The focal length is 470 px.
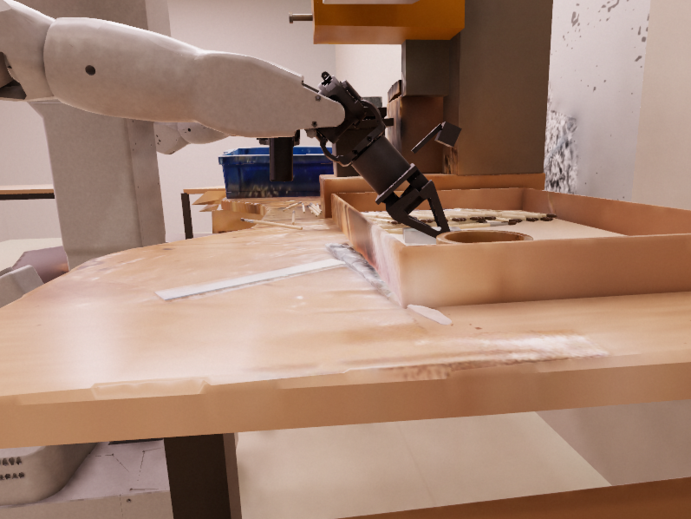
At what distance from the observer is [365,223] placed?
530mm

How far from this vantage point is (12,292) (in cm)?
106.0

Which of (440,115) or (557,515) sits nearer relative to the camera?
(557,515)

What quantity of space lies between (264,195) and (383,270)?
111.5cm

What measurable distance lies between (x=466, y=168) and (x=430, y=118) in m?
0.164

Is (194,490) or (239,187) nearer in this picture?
(194,490)

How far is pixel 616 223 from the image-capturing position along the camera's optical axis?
0.673 metres

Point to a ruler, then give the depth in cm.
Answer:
(179,293), 43.7 cm

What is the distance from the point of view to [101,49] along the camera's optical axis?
1.719 feet

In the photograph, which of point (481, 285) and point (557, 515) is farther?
point (481, 285)

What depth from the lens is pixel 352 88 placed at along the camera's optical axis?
0.581 m

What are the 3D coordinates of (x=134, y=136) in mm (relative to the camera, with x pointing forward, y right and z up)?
(1004, -435, 258)

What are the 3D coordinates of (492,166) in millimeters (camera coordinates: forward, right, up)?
(962, 312, 196)

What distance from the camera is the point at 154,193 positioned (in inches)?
43.88

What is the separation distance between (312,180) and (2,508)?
1072mm

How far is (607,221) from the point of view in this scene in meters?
0.693

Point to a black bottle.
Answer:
[280, 162]

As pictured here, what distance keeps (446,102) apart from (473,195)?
219 mm

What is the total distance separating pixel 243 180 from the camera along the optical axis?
1486 millimetres
